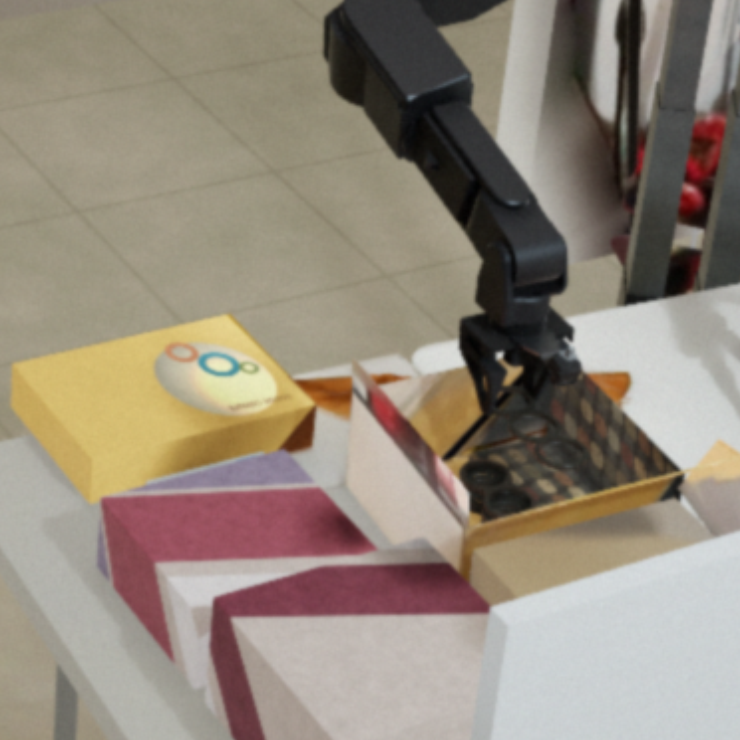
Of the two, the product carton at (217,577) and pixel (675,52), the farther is pixel (675,52).
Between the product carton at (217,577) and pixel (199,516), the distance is 10 cm.
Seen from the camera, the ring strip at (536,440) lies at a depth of 271 cm.
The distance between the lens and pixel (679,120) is 326 cm.
